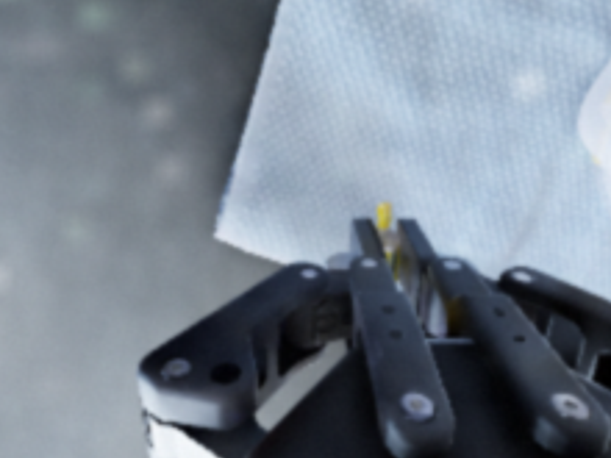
* **camera-to-pixel (268, 201) distance:** 21.1 centimeters
* **pixel (570, 223) depth estimate:** 24.1 centimeters
* **sensor-to-pixel (145, 276) distance:** 25.8 centimeters
* **pixel (279, 87) camera distance:** 20.3 centimeters
* **pixel (51, 209) depth value:** 23.8 centimeters
* **measured depth of pixel (484, 315):** 9.8 centimeters
* **true distance pixel (145, 276) to pixel (484, 315):** 21.0 centimeters
* **pixel (570, 223) distance from pixel (329, 68):** 15.8 centimeters
